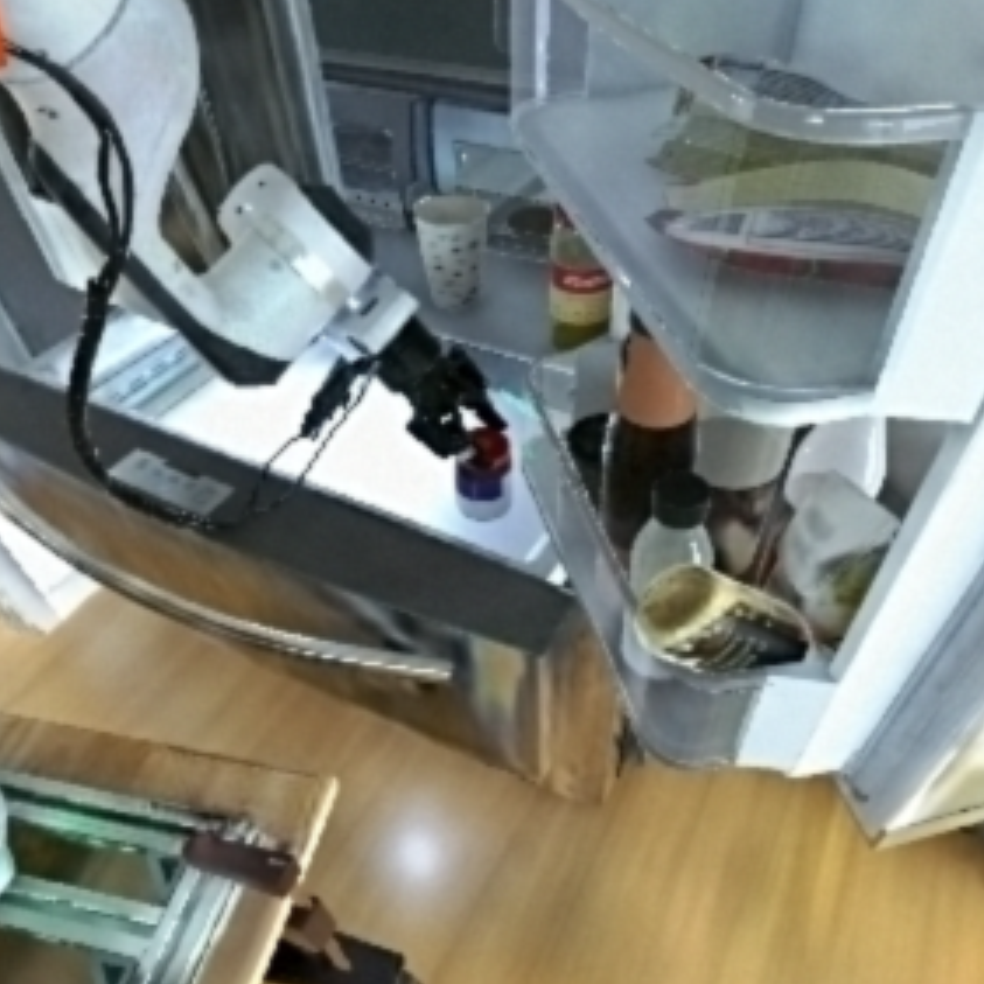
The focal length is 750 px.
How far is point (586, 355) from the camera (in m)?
0.625
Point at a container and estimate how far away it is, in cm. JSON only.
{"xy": [733, 625], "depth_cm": 38.6}
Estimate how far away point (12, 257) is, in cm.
126.3
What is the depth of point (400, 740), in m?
1.509
